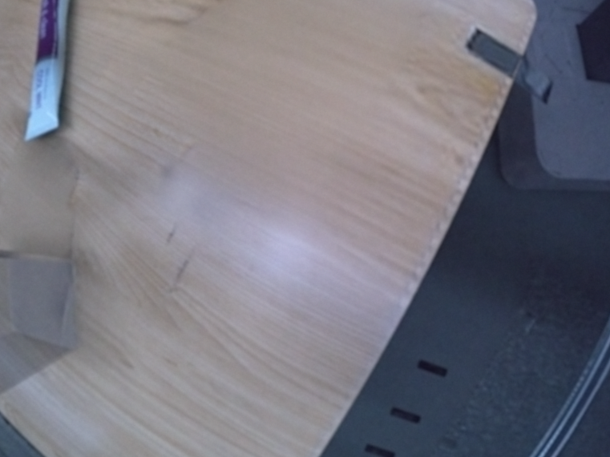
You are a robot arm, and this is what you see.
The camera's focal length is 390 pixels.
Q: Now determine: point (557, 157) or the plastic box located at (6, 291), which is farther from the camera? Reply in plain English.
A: Of point (557, 157) and the plastic box located at (6, 291), the one sitting further away is point (557, 157).
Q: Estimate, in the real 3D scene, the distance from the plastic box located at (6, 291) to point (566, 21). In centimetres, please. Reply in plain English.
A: The real-world distance between the plastic box located at (6, 291) and point (566, 21) is approximately 88.3 centimetres.
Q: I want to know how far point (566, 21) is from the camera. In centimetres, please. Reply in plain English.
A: The estimated depth of point (566, 21) from the camera is 53.4 centimetres.
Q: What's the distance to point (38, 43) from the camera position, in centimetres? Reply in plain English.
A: The depth of point (38, 43) is 26.9 centimetres.
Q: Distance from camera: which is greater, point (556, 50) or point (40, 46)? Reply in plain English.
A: Between point (556, 50) and point (40, 46), the object deeper in the scene is point (556, 50).
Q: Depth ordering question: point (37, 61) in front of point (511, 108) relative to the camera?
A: Yes.
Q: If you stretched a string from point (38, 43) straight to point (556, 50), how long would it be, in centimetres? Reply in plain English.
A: The 3D distance between point (38, 43) and point (556, 50) comes to 76.7 centimetres.
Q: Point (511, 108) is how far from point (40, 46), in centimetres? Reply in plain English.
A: The actual distance between point (40, 46) and point (511, 108) is close to 75.6 centimetres.
